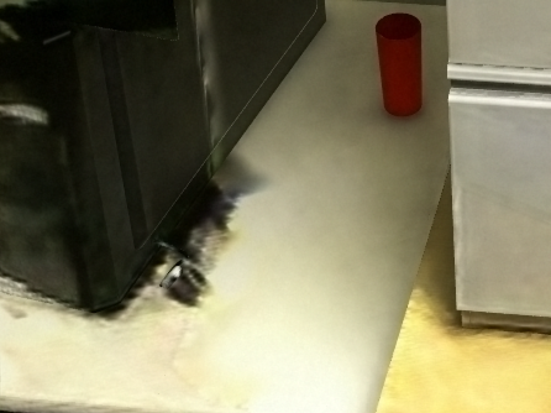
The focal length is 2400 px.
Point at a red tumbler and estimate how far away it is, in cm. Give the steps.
Location: (400, 88)
Endpoints: (397, 12), (400, 116)
Size in pixels = sqrt((400 - 397)^2 + (116 - 12)^2) = 104 px
Physical size ≈ 12.9 cm
Depth = focal length * physical size / size in pixels = 2400 * 12.9 / 104 = 297.7 cm
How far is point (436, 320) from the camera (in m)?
2.454
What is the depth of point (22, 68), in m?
2.521
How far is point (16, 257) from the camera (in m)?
2.739
